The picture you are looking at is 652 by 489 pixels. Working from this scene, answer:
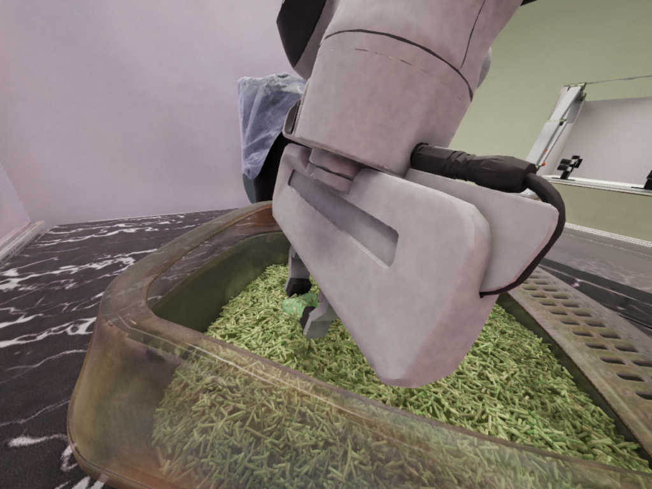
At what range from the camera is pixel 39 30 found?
0.389 metres

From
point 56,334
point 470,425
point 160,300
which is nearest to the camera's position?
point 470,425

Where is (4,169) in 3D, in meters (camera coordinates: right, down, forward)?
(-0.621, -0.146, 0.423)

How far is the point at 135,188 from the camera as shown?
21.27 inches

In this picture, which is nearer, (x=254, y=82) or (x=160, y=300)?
(x=160, y=300)

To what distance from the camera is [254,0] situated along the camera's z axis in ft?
1.725

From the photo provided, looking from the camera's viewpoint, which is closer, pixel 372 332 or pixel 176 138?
pixel 372 332

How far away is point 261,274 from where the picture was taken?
0.974ft

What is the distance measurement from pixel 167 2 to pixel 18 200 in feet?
1.663

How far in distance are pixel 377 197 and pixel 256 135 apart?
0.365 metres

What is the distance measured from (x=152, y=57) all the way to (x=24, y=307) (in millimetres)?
532

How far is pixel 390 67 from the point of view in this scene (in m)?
0.088

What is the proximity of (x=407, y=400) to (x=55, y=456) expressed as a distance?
0.739 feet

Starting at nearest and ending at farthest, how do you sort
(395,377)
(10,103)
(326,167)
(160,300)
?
(395,377) → (326,167) → (160,300) → (10,103)

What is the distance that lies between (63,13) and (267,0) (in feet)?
1.328

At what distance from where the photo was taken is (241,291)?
26.0 cm

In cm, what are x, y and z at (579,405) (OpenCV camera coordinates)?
(18.9, 12.0, 16.3)

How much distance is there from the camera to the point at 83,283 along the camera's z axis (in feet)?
0.917

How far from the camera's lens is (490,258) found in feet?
0.231

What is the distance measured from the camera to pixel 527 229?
6.3 centimetres

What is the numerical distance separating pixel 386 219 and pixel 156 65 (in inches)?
26.69

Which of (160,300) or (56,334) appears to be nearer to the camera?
(160,300)

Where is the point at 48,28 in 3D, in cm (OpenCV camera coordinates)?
(-49.9, -38.8, 39.3)
